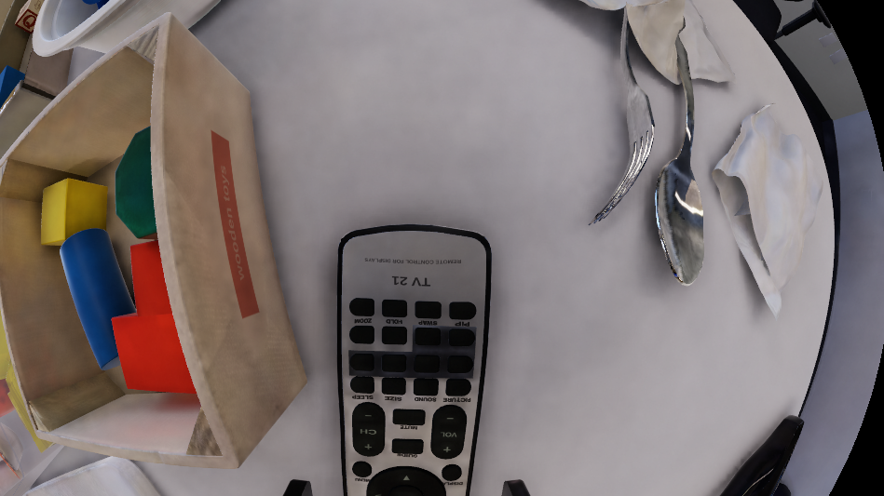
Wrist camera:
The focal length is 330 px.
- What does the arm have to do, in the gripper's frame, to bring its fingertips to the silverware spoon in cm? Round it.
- 13 centimeters right, 11 centimeters up and 1 centimeter forward
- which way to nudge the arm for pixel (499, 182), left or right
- Right
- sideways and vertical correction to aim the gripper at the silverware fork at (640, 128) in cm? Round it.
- 10 centimeters right and 15 centimeters up
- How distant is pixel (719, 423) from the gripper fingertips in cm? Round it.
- 20 centimeters
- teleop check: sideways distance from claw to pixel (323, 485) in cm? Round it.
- 4 centimeters left
